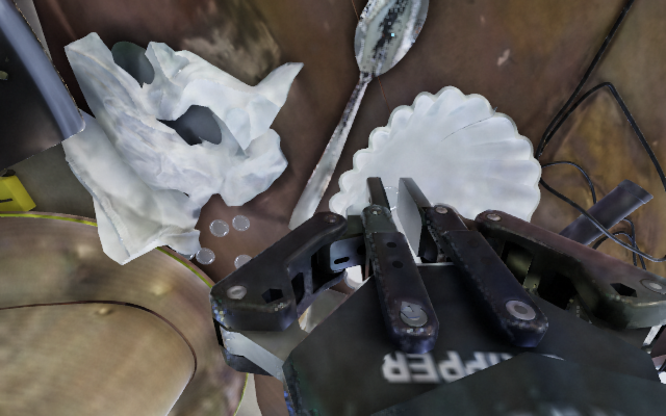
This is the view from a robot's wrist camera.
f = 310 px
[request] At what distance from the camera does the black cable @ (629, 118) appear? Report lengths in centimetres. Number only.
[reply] 24.3
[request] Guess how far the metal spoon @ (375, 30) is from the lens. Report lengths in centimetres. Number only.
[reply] 21.6
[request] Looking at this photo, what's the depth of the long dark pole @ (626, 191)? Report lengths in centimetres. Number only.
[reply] 22.4
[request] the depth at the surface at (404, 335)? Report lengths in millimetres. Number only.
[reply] 69
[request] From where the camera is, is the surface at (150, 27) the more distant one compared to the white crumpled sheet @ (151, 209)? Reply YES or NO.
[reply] NO
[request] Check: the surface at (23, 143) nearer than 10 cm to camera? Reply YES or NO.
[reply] NO
